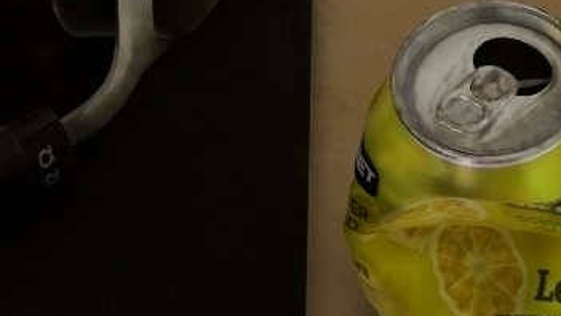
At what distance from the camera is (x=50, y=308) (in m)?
1.34

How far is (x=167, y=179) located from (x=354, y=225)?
98 millimetres

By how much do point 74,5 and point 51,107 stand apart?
5.2 cm

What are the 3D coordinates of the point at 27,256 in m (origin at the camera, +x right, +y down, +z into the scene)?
(-0.072, 0.028, 1.348)

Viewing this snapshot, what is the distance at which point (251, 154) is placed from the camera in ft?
4.48

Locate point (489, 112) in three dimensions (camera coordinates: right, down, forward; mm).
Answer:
(55, -12, 1239)

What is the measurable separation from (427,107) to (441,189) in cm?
2.3

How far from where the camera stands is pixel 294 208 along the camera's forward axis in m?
1.36

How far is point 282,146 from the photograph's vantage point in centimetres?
136.8

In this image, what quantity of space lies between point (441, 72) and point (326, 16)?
15.0 cm

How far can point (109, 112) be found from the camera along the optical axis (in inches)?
52.65

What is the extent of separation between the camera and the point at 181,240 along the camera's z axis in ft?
4.43

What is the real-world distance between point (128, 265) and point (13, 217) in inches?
1.46

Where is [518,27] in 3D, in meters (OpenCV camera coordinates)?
(0.064, -0.035, 1.258)

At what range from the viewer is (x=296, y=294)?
134.0 centimetres

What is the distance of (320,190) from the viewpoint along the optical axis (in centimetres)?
136.3

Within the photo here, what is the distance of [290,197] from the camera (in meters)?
1.36
